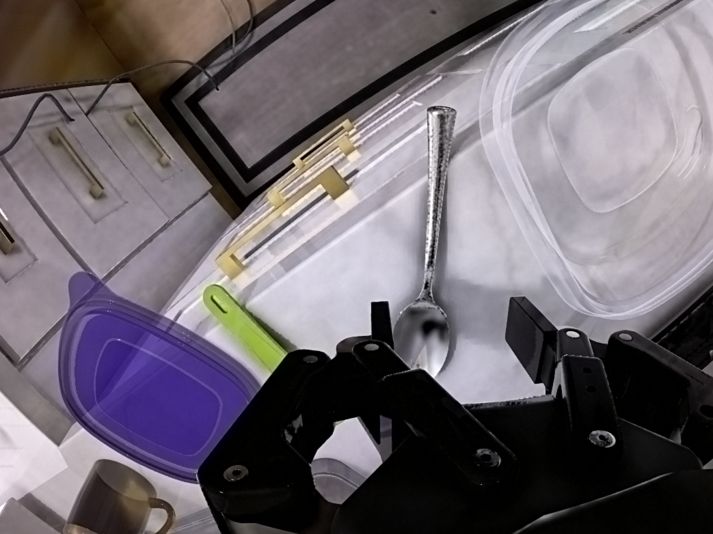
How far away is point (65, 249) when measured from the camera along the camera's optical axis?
484 millimetres

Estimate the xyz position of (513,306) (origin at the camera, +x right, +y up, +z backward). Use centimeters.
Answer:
(6.4, -1.7, -15.8)

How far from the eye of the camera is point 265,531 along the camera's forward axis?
0.224 ft

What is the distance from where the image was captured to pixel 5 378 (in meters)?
0.306

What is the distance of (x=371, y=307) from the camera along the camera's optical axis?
6.14 inches

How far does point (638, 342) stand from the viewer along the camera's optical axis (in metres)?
0.108

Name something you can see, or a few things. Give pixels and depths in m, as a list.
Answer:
- purple lid (137, 368): 0.259 m
- silver spoon (424, 323): 0.237 m
- green measuring spoon (258, 349): 0.238 m
- clear plastic container (671, 178): 0.195 m
- brown mug (110, 498): 0.280 m

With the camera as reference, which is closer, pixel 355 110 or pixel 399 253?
pixel 399 253

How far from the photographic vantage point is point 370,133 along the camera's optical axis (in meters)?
0.599

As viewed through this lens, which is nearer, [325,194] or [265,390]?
[265,390]

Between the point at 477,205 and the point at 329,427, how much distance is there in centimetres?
14.1

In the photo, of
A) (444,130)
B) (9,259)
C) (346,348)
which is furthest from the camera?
(9,259)

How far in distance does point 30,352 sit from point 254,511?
19.55 inches

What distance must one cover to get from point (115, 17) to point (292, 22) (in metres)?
0.564

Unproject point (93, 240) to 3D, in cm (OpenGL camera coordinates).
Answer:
(-41.2, 3.8, -54.5)

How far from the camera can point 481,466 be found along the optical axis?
0.065m

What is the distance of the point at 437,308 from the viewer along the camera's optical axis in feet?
0.742

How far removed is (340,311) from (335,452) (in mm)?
132
